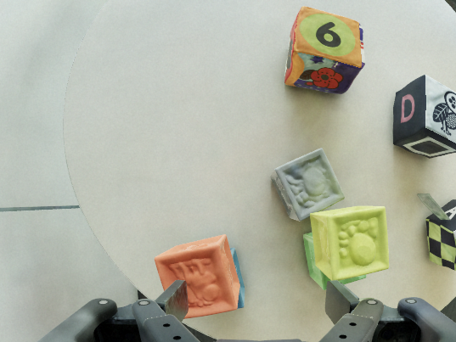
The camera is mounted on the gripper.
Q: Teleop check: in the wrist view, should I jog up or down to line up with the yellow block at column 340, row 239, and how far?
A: up by 2.8 cm
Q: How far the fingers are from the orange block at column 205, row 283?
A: 4.5 cm
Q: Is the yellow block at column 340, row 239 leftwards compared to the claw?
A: no
